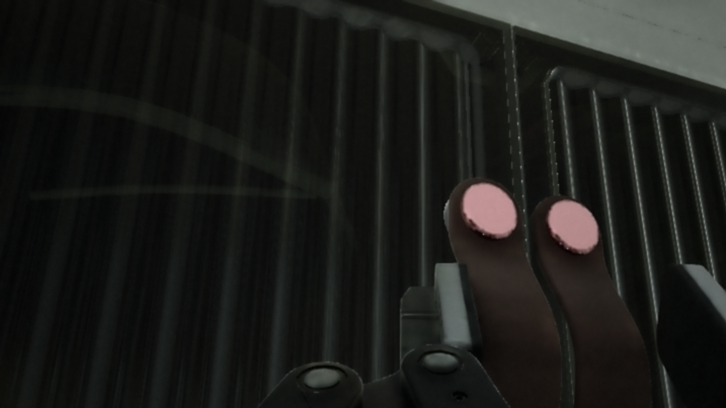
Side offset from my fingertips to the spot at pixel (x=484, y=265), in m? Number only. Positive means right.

-0.014

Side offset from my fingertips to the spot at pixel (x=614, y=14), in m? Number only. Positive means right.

+0.034

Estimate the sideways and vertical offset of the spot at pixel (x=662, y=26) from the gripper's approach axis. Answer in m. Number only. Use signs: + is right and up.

+0.052, +0.046

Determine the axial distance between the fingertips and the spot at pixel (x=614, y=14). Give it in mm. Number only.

104

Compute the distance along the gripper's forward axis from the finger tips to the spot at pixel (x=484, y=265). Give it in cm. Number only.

1.6

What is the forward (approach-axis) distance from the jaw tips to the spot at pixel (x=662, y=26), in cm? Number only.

11.0

